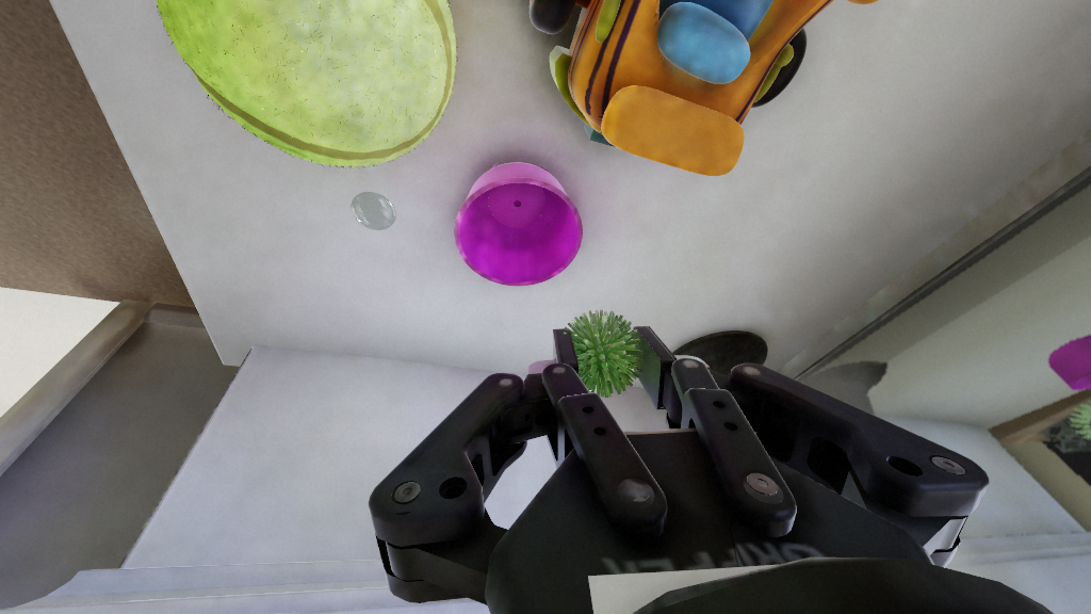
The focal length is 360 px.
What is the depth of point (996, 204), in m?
0.218
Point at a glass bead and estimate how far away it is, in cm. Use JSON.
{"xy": [369, 216], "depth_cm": 17.8}
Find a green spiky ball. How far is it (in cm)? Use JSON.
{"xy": [605, 345], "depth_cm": 15.2}
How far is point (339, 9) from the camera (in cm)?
7.1
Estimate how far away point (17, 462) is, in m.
0.919
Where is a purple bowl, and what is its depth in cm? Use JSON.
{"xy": [536, 215], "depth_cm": 19.5}
